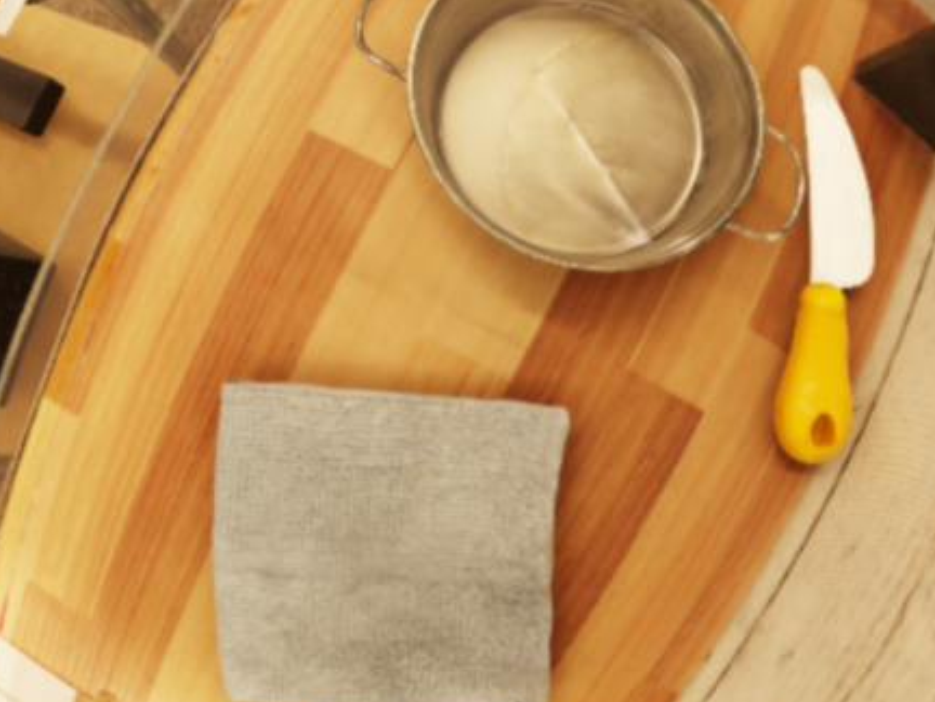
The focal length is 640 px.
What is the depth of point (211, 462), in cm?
19.0
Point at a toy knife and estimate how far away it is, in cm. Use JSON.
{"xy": [834, 252], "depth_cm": 17.6}
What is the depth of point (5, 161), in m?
0.531
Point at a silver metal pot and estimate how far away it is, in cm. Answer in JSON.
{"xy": [633, 105], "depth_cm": 18.0}
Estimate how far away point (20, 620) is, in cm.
19.6
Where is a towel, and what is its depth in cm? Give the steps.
Location: (451, 581)
Edge pixels: (212, 539), (553, 566)
Apparent span = √((553 − 212)² + (566 − 539)²) = 342 px
Real span ≈ 10.1 cm
Depth = focal length × real span / apparent span = 640 × 10.1 / 342 = 18.9 cm
